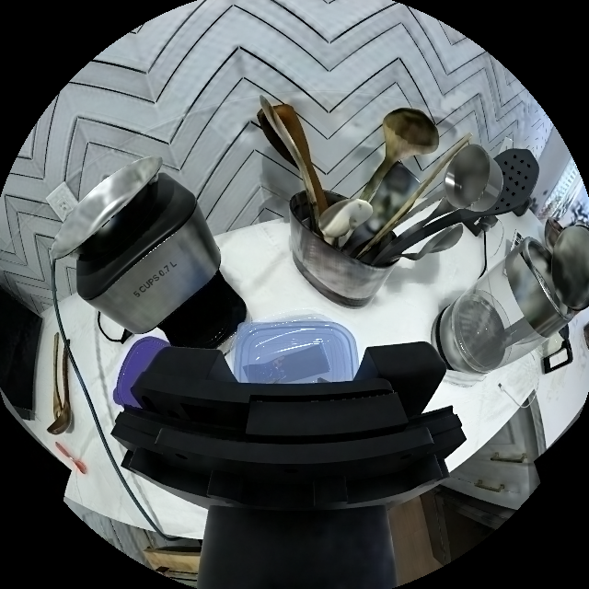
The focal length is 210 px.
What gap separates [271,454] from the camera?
26 mm

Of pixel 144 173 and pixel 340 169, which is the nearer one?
pixel 144 173

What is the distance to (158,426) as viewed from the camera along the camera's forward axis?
34mm

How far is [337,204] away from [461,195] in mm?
146

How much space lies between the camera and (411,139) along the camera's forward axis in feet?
0.688

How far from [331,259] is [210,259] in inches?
6.41

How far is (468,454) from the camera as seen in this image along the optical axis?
210 millimetres

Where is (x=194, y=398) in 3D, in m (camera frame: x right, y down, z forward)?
(-0.020, 0.021, 0.035)

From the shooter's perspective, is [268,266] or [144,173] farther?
[268,266]

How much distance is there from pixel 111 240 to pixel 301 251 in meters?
0.279

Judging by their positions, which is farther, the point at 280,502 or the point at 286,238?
the point at 286,238

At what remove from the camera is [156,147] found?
262 millimetres

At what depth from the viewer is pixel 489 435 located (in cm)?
21.6

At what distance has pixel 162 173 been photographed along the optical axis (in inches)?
7.83

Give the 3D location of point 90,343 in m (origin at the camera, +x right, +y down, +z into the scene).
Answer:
(-0.506, 0.122, 0.348)

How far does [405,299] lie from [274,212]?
0.349 meters

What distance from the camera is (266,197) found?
439mm

